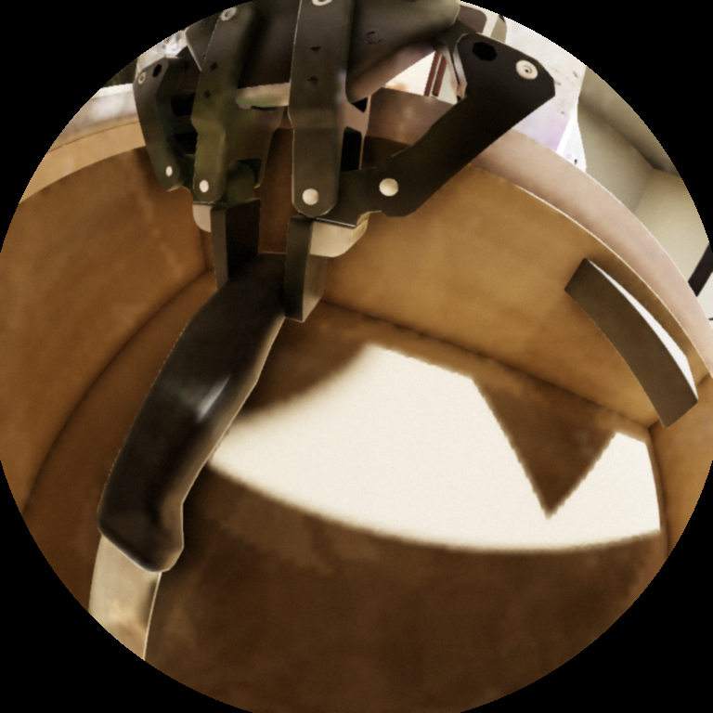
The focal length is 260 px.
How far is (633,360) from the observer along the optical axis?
0.054 meters

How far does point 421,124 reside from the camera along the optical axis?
0.061m

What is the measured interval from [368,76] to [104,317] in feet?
0.401

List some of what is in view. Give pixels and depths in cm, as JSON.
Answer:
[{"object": "black-handled knife", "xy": [211, 338], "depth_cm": 6.6}]

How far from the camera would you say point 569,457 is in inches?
3.36

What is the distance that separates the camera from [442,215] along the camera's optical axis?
0.079 meters

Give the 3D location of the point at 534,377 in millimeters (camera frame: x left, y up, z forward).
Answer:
(-97, -11, 116)

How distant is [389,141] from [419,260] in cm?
4.8

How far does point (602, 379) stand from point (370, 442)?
5.61 inches

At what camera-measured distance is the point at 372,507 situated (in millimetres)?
66

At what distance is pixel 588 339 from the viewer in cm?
9.0

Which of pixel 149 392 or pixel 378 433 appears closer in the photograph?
pixel 149 392

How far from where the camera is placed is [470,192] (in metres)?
0.069

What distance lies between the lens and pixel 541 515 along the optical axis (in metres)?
0.067

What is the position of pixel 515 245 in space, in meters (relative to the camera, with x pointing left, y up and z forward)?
(-0.060, 0.042, 0.077)

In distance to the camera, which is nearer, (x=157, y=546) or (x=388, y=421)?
(x=157, y=546)

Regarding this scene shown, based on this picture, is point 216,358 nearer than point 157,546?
No
